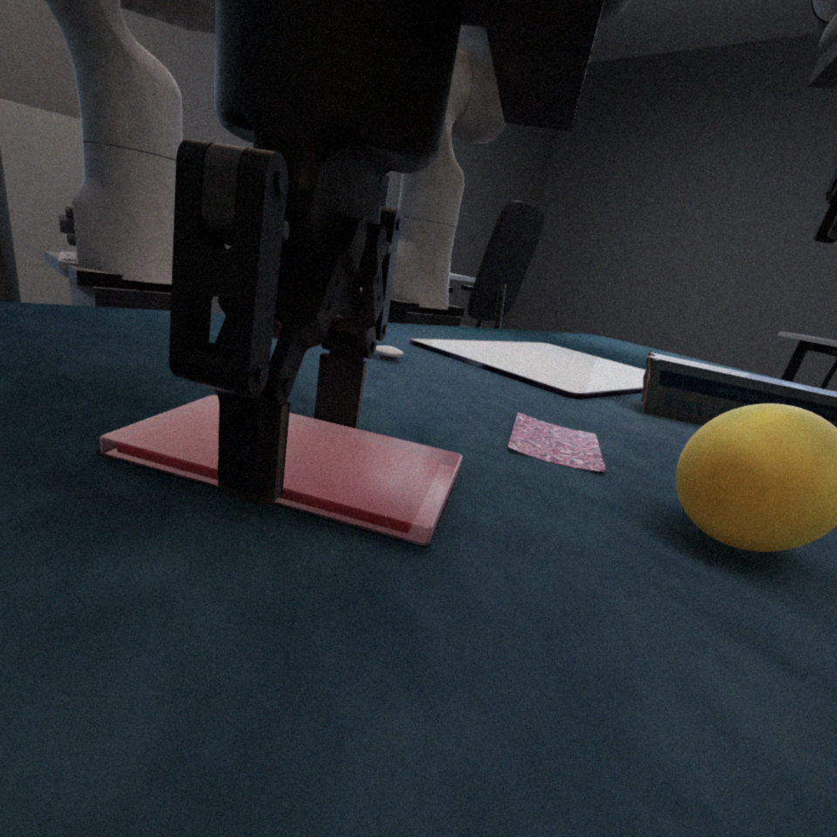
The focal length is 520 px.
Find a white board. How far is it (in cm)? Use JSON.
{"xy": [597, 381], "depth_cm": 53.4}
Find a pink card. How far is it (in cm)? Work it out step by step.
Pixel: (534, 432)
Edges: (512, 431), (602, 456)
Apparent size = sqrt((602 - 512)**2 + (456 - 431)**2) = 93 px
Actual size ~ 5.5 cm
Distance = focal length * actual size / apparent size = 520 * 5.5 / 93 = 30.8 cm
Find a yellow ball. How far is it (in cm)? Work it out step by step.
Pixel: (740, 464)
Edges: (767, 403), (767, 551)
Apparent size = 551 - 403 = 148 px
Actual size ~ 6.0 cm
Distance = focal length * actual size / apparent size = 520 * 6.0 / 148 = 21.1 cm
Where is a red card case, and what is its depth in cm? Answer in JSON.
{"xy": [331, 463], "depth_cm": 21.2}
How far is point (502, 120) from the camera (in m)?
0.888
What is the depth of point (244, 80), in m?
0.144
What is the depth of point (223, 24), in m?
0.145
